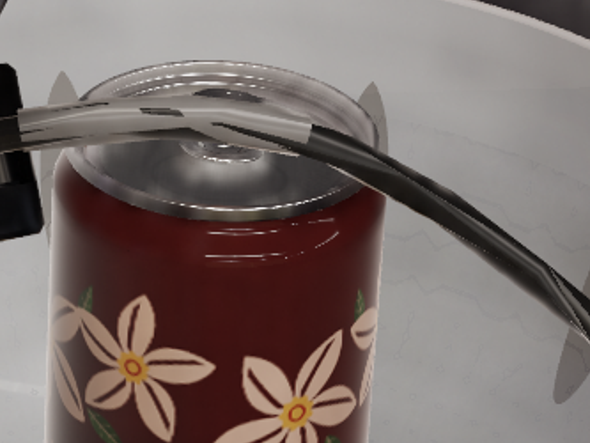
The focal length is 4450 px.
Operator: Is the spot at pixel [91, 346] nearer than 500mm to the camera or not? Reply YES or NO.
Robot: NO
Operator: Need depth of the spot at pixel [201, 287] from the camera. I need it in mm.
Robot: 740
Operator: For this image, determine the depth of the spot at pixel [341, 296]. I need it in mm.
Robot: 752
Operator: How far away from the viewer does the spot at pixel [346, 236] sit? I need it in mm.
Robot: 747
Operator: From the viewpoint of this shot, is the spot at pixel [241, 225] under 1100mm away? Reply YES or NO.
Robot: YES
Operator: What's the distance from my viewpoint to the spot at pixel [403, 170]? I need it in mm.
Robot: 621
